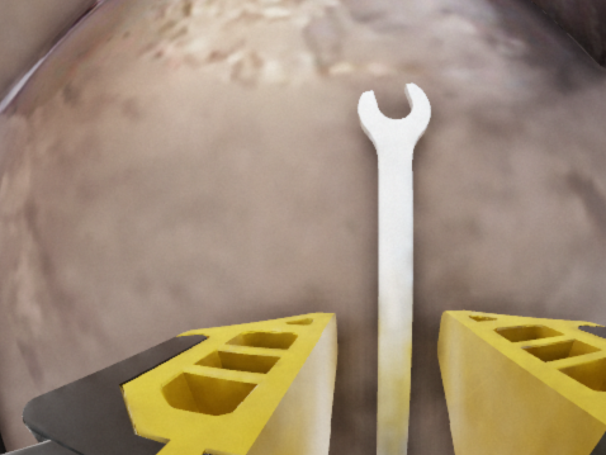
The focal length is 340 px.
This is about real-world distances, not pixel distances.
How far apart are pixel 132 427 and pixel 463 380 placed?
0.199 ft

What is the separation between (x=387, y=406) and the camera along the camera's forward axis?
0.254ft

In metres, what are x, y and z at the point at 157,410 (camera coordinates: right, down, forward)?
(-0.016, 0.019, 0.031)

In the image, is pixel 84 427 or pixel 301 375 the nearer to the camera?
pixel 84 427

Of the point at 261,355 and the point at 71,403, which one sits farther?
the point at 261,355

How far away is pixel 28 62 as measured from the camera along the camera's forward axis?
5.46 inches

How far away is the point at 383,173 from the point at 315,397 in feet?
0.20

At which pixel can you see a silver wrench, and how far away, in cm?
(391, 330), 8.1 cm

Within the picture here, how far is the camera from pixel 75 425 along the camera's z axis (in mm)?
24

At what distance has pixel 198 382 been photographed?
0.139ft

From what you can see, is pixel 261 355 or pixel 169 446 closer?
pixel 169 446

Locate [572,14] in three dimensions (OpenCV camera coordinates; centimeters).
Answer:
(9.7, -7.9, 8.0)

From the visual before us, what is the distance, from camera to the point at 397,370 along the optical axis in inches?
3.10

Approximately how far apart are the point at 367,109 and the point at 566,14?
0.09m

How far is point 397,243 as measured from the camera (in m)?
0.09

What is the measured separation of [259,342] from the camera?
6.6cm

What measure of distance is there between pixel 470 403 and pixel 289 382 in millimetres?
39

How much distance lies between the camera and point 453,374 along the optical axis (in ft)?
0.22
